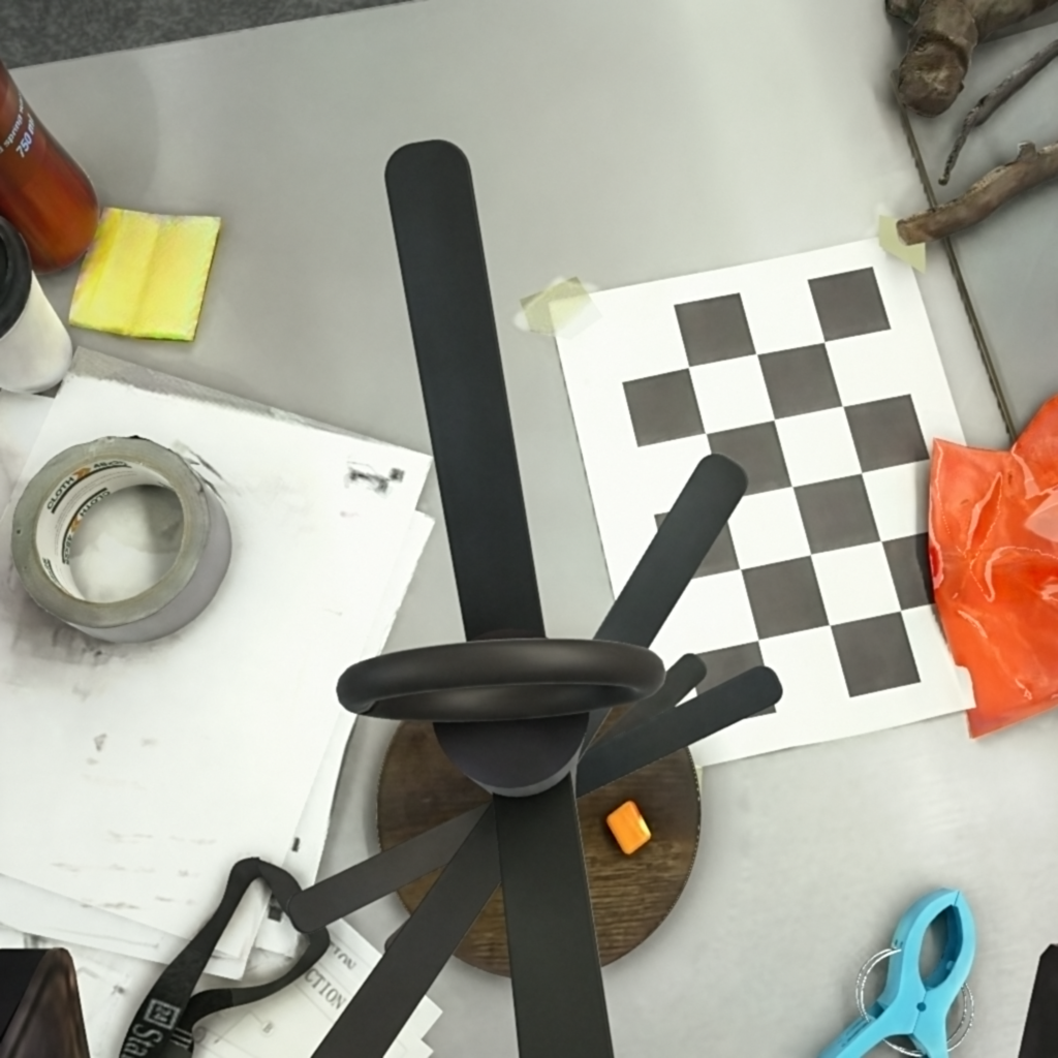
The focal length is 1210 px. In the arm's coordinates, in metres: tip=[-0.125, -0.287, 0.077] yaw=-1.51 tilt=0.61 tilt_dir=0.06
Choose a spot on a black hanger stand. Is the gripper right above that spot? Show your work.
Black hanger stand: pixel (527, 836)
Going straight down, the gripper lands at: (547, 915)
Error right in the picture ≈ -0.003 m
Error up in the picture ≈ 0.010 m
Picture right, in the arm's axes = (cos(yaw), sin(yaw)) = (cos(-1.51), sin(-1.51)) = (0.061, -0.998)
Picture up, in the arm's axes = (-sin(yaw), cos(yaw)) = (0.998, 0.061)
Move = error right × picture right + error up × picture up = -0.003 × (0.061, -0.998) + 0.010 × (0.998, 0.061) = (0.010, 0.004) m
Goal = tip + move = (-0.125, -0.287) + (0.010, 0.004) = (-0.115, -0.283) m
Distance to move = √(0.010² + 0.004²) = 0.011 m
Lined up (within 0.02 m)? 0.011 < 0.02, so yes
